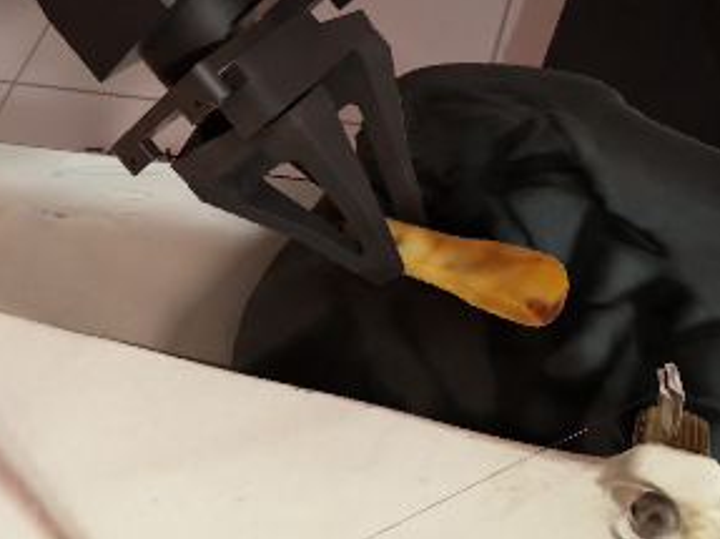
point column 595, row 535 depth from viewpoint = 161 mm
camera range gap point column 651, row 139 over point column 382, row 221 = 123 mm
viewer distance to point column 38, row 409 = 193 mm
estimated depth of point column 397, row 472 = 173 mm
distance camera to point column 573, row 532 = 162 mm
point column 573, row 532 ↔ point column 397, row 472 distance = 33 mm
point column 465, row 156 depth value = 390 mm
